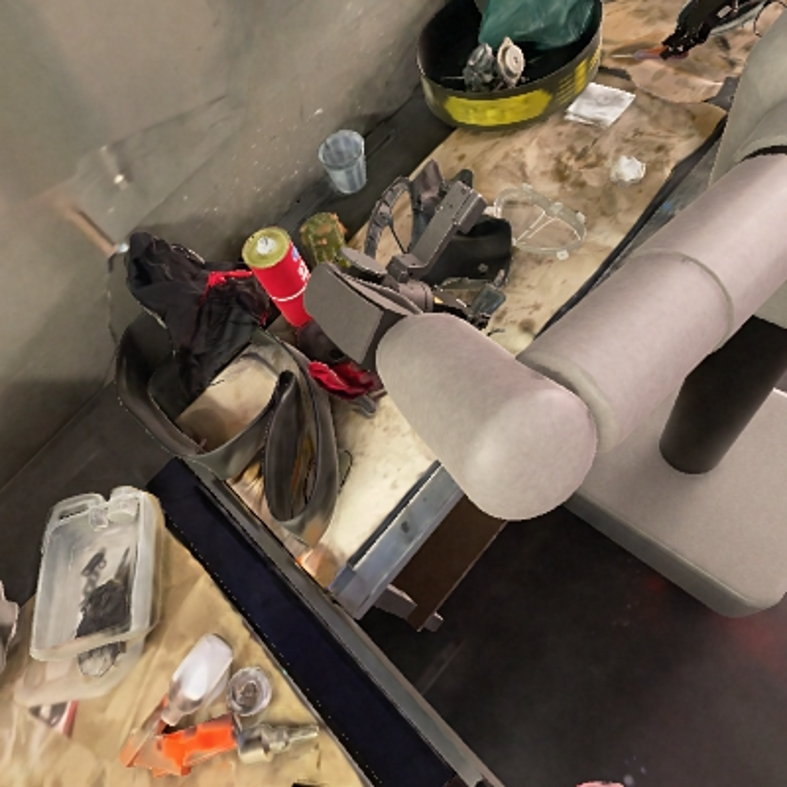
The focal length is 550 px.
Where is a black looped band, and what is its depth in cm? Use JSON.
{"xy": [286, 453], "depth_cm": 88.5}
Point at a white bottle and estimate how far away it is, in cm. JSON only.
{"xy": [187, 679], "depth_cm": 75.3}
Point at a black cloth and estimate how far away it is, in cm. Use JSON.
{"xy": [221, 302], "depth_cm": 97.8}
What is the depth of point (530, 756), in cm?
131.2
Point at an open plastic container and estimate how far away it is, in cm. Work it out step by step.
Position in the image: (130, 545)
Edge pixels: (93, 649), (102, 495)
Size in pixels = √((102 - 93)² + (649 - 495)²) = 154 px
Physical size ≈ 24.5 cm
Depth = focal length × physical size / size in pixels = 550 × 24.5 / 154 = 87.5 cm
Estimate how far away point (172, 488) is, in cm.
95.8
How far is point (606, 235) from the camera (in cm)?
96.8
